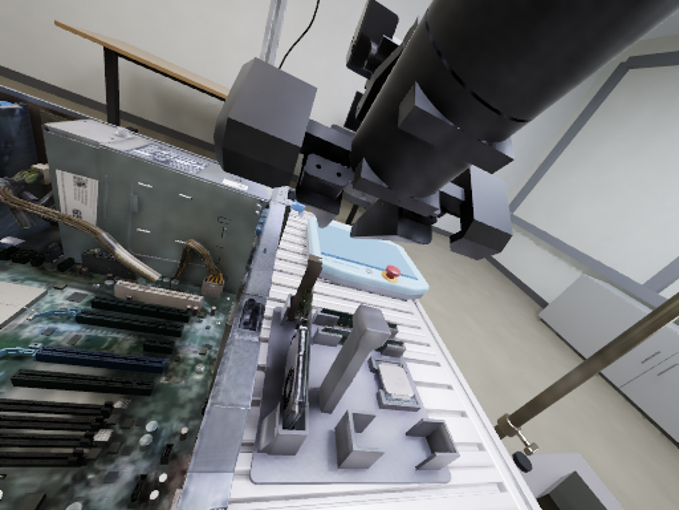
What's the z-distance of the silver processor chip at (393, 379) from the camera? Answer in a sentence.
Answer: It's about 33.3 centimeters away.
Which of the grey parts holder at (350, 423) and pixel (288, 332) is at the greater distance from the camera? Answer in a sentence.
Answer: Pixel (288, 332) is farther.
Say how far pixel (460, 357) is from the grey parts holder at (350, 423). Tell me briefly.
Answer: 159.7 centimeters or so.
